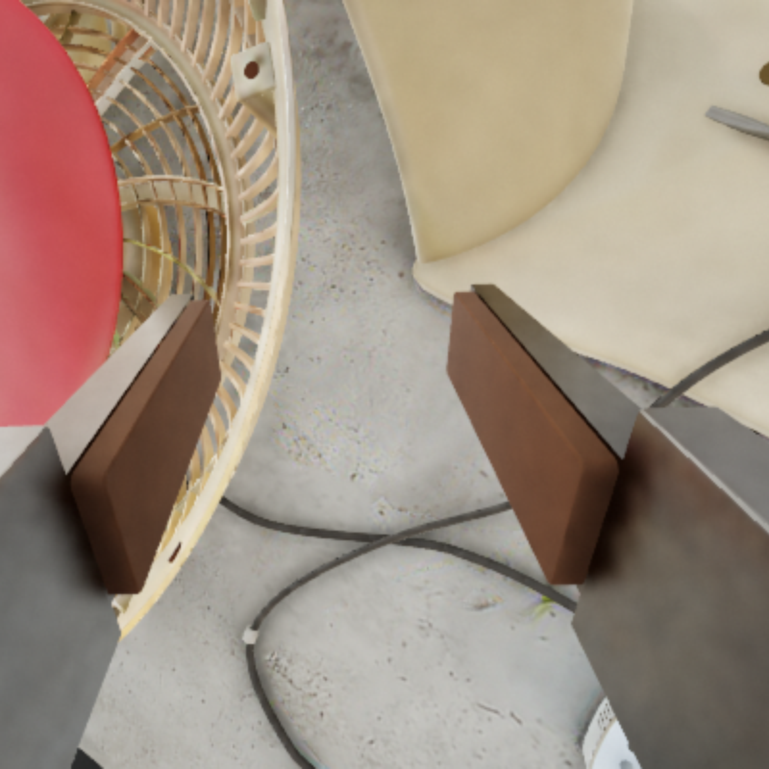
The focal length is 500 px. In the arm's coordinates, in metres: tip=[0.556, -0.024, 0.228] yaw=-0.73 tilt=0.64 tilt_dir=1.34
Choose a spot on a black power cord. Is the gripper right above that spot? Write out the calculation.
Black power cord: pixel (446, 548)
Spot straight below the gripper: (449, 380)
Gap right in the image ≈ -0.004 m
Gap up in the image ≈ -0.084 m
Image right, in the arm's axes = (cos(yaw), sin(yaw)) = (cos(-0.73), sin(-0.73)) = (0.745, -0.667)
Image up, in the arm's axes = (-sin(yaw), cos(yaw)) = (0.667, 0.745)
Move = gap right × image right + gap up × image up = -0.004 × (0.745, -0.667) + (-0.084) × (0.667, 0.745) = (-0.059, -0.060) m
New position = tip + move = (0.556, -0.024) + (-0.059, -0.060) = (0.497, -0.084) m
Length of the move = √((-0.059)² + (-0.060)²) = 0.084 m
Lined up (within 0.02 m)? 0.084 ≥ 0.02, so no
